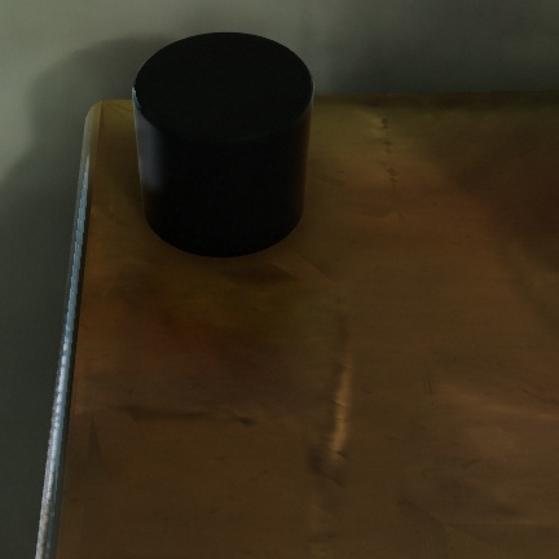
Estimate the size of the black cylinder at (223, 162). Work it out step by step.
True size ≈ 7.1 cm
Opposite edges: (223, 32), (223, 257)
Apparent size = 257 − 32 = 225 px
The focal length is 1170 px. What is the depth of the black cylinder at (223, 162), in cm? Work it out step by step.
Depth = focal length × true size / apparent size = 1170 × 7.1 / 225 = 36.9 cm
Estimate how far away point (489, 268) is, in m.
0.364
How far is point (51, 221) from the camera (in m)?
0.516
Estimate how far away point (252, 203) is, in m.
0.359
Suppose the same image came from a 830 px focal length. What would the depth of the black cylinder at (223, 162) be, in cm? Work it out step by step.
Depth = focal length × true size / apparent size = 830 × 7.1 / 225 = 26.2 cm
